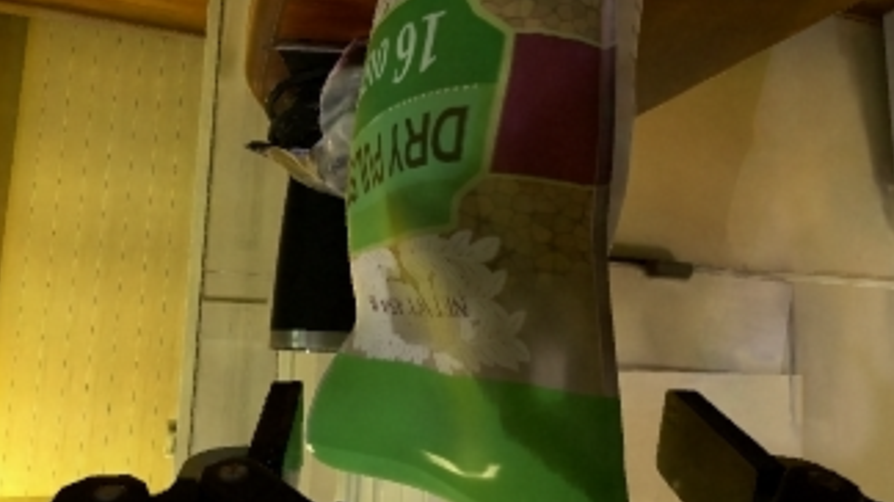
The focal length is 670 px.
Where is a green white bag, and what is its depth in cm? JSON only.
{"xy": [475, 136], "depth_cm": 14.5}
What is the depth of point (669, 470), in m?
0.154
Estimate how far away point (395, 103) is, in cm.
16.0
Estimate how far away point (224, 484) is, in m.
0.106
